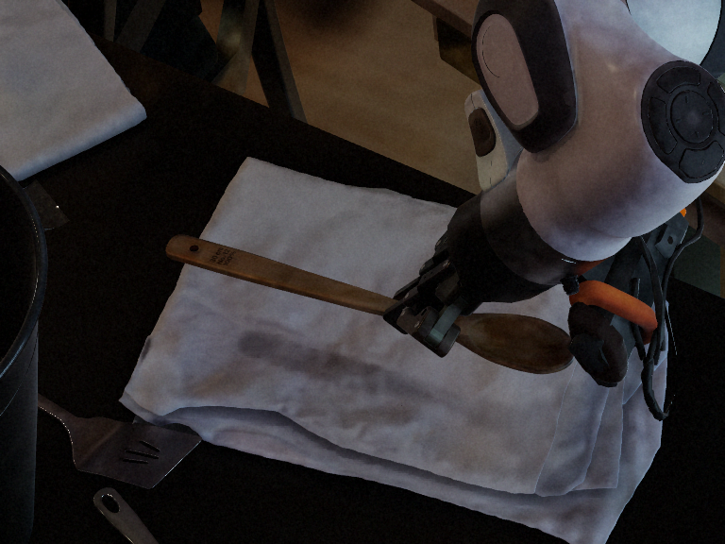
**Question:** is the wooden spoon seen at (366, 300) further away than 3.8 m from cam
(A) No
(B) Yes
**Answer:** A

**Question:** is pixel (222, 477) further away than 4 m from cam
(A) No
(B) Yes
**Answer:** A

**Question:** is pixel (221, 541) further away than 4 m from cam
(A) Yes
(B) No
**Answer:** B

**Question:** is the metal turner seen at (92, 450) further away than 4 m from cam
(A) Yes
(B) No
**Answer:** B

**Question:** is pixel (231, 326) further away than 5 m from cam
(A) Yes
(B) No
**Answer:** B

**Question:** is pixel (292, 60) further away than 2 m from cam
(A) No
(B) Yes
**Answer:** B

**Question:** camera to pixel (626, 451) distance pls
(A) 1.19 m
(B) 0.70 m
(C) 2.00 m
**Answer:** C

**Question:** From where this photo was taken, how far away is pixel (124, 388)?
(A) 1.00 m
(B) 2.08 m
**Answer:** B

